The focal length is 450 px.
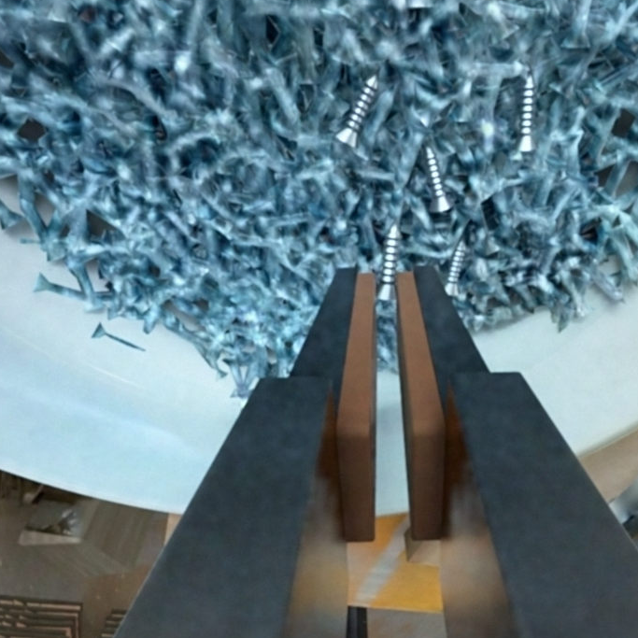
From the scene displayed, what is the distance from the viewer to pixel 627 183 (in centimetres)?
8.9

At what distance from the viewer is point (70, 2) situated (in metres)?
0.09

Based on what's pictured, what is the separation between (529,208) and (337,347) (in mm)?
63

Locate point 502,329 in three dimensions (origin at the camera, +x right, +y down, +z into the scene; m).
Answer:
(0.047, 0.003, 0.108)

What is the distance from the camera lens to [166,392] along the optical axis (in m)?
0.12

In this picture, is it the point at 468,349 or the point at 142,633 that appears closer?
the point at 142,633

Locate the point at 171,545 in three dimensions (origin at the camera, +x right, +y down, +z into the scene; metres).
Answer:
(-0.007, 0.012, 0.024)

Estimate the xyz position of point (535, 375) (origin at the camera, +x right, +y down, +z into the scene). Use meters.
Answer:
(0.055, 0.014, 0.104)

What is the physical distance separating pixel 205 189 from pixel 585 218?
3.15 inches

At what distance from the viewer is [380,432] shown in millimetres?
117

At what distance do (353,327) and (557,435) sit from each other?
3.4 centimetres

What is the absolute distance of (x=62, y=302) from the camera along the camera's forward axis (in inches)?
4.31

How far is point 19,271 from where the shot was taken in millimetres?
106

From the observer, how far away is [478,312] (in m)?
0.10

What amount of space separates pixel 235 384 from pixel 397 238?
63 millimetres

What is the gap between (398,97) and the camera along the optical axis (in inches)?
3.45

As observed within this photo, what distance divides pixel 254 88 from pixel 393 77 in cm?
2.6

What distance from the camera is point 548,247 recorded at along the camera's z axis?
9.5 centimetres

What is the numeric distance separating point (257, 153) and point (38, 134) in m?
0.04
